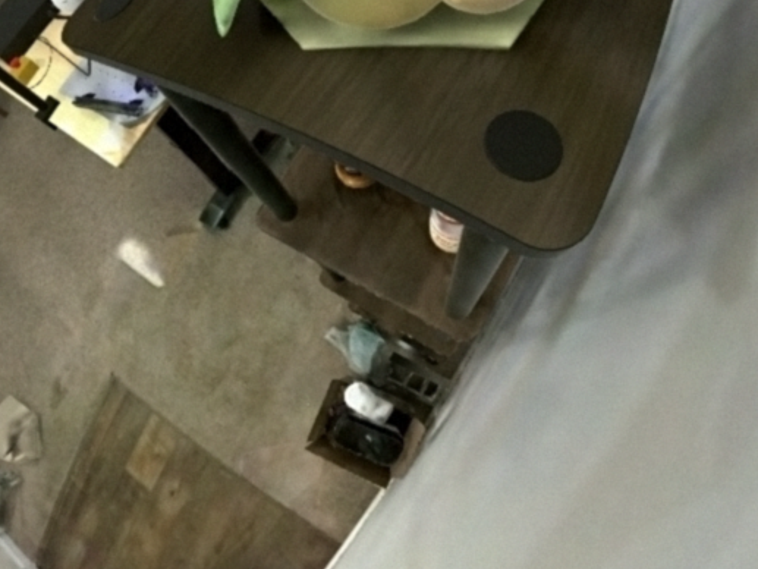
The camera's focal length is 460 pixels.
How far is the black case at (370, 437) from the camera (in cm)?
134.3
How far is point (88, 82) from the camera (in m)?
1.062
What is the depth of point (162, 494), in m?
1.584
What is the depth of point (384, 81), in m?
0.156
